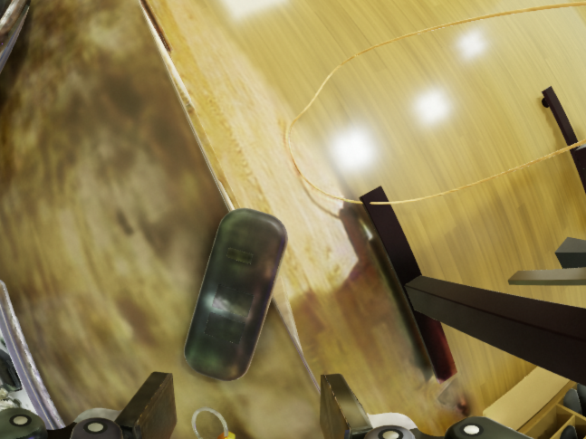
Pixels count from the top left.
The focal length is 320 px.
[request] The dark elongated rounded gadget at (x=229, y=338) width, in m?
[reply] 0.036
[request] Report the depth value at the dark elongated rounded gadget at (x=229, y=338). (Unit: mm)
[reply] 147
